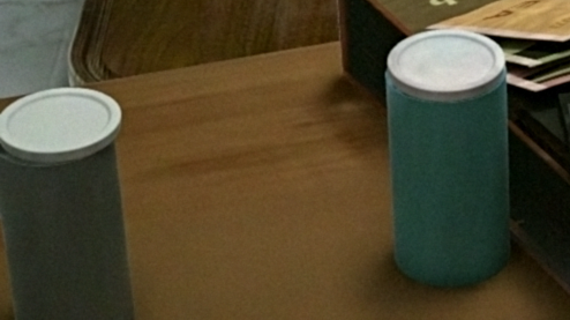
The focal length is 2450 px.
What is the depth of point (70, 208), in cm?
85.9
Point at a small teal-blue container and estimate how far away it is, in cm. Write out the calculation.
Position in the image: (454, 144)
Opposite edges: (391, 178), (508, 175)
Apparent size = √((508 - 391)² + (178 - 175)²) = 117 px
Actual size ≈ 4.4 cm
Depth = focal length · actual size / apparent size = 2450 · 4.4 / 117 = 92.1 cm
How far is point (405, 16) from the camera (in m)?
1.000
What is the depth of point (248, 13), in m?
1.342
